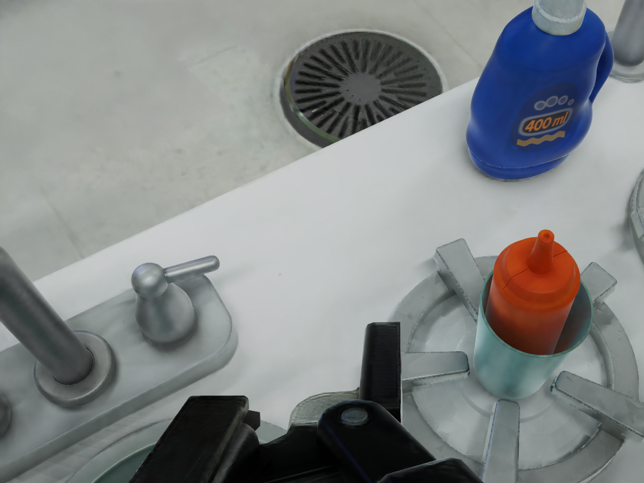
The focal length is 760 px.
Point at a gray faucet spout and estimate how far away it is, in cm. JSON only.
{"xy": [69, 352], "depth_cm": 34.7}
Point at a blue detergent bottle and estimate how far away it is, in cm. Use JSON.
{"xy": [544, 119], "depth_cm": 40.7}
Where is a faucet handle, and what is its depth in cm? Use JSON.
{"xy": [158, 307], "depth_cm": 35.8}
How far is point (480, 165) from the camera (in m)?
0.450
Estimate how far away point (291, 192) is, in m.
0.450
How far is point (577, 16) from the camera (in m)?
0.364
